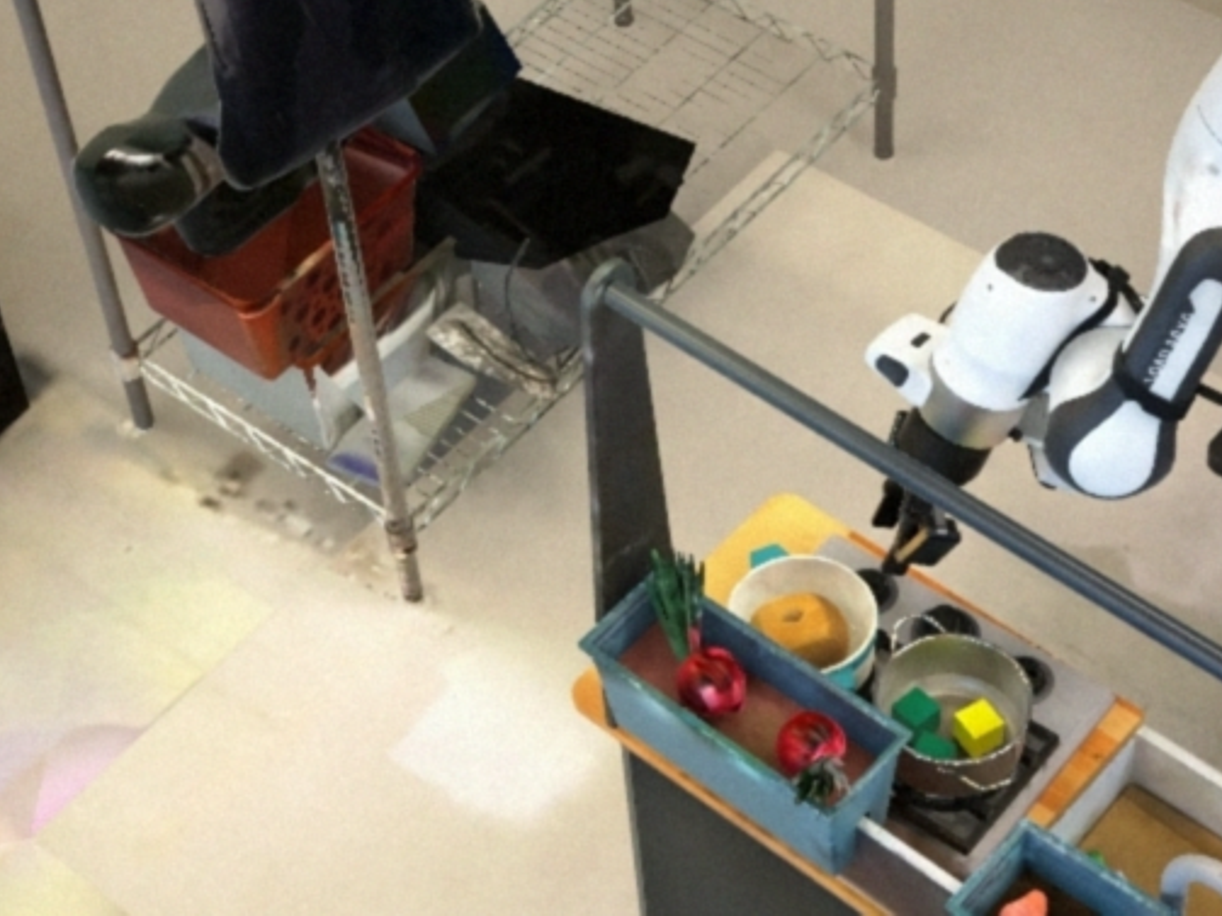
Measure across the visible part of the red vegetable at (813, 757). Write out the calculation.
Actual size ≈ 4.8 cm
Opposite edges: (786, 769), (845, 745)
Size in pixels = √((845 - 786)² + (769 - 745)²) = 64 px
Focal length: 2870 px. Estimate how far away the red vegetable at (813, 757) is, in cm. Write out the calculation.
Distance = focal length × actual size / size in pixels = 2870 × 4.8 / 64 = 215.2 cm
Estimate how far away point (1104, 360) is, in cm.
219.4
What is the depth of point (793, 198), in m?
3.649
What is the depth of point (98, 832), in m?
3.041
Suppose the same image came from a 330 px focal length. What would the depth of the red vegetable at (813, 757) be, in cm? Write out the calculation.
Distance = focal length × actual size / size in pixels = 330 × 4.8 / 64 = 24.8 cm
